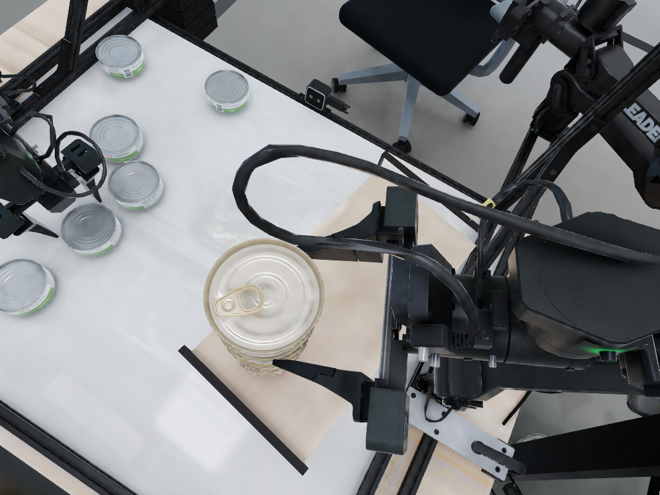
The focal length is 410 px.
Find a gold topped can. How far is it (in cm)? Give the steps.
Pixel: (269, 286)
Edge pixels: (221, 338), (306, 253)
Apparent size = sqrt((306 - 221)^2 + (338 - 253)^2) = 120 px
Physical size ≈ 8.6 cm
Depth = focal length * physical size / apparent size = 410 * 8.6 / 120 = 29.4 cm
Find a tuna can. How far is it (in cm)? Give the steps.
Pixel: (129, 191)
Edge pixels: (117, 166), (155, 203)
Apparent size = sqrt((155 - 117)^2 + (203 - 166)^2) = 53 px
Physical size ≈ 9.1 cm
Depth = focal length * physical size / apparent size = 410 * 9.1 / 53 = 70.4 cm
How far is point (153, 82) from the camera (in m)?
0.84
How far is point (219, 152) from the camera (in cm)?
79.6
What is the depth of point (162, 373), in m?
0.64
